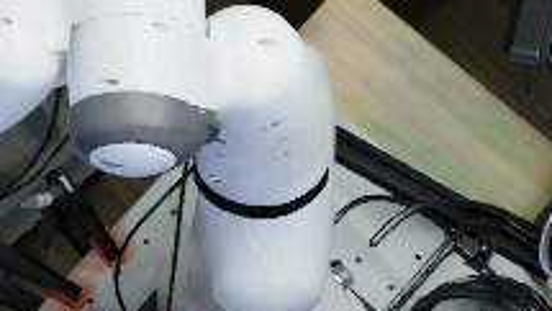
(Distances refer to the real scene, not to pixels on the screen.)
Distance (the spot at pixel x=103, y=68, the spot at pixel x=545, y=152) - 0.88 m
farther one between the spot at pixel x=363, y=206 and the spot at pixel x=211, y=65 - the spot at pixel x=363, y=206
camera-to-spot at pixel x=512, y=273 distance - 4.27 m
distance from camera to the spot at pixel x=39, y=281 - 4.20 m
the spot at pixel x=394, y=145 compared to the spot at pixel x=103, y=68, nearer - the spot at pixel x=103, y=68
the spot at pixel x=545, y=152 depth estimate - 4.33 m
